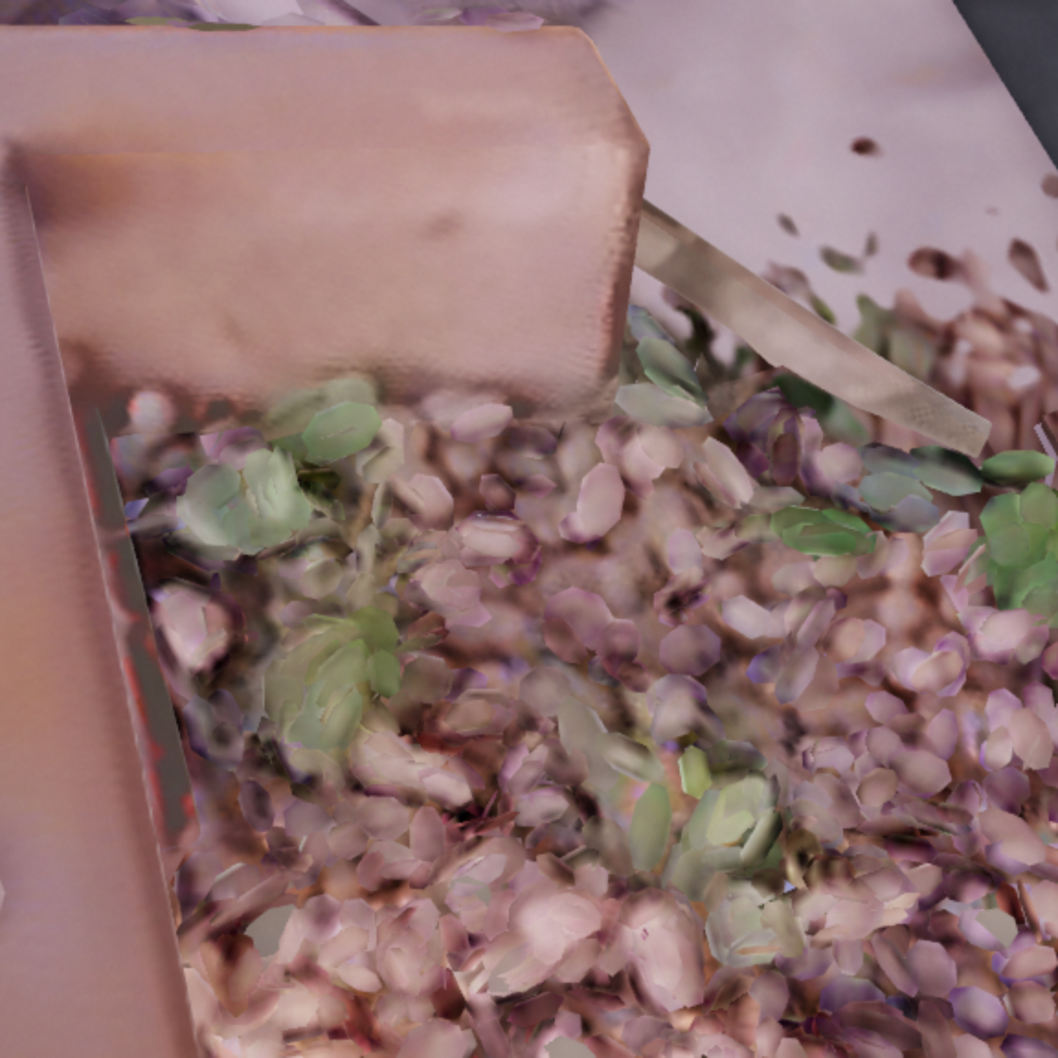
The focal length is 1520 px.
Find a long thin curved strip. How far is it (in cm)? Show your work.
Pixel: (704, 265)
Endpoints: (785, 367), (818, 316)
Size in the image = sqrt((818 - 785)^2 + (367 - 316)^2) = 61 px
True size: about 2.0 cm
Distance from the camera = focal length * true size / size in the image = 1520 * 2.0 / 61 = 49.8 cm
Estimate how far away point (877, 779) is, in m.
0.422
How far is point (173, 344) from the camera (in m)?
0.436
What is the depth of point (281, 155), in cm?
39.1
